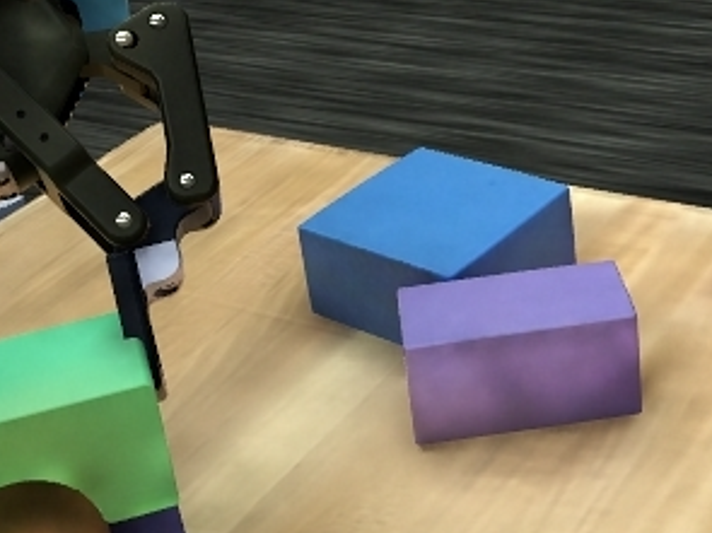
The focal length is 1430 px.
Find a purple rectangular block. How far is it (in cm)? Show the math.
Position in the image: (565, 375)
Endpoints: (405, 367), (639, 335)
Size in the image = √((639 - 405)² + (367 - 335)²) = 236 px
Actual size ≈ 7.6 cm
Distance = focal length · actual size / size in the image = 1430 · 7.6 / 236 = 46.1 cm
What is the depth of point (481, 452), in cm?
46.8
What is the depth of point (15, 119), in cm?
37.4
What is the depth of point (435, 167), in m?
0.57
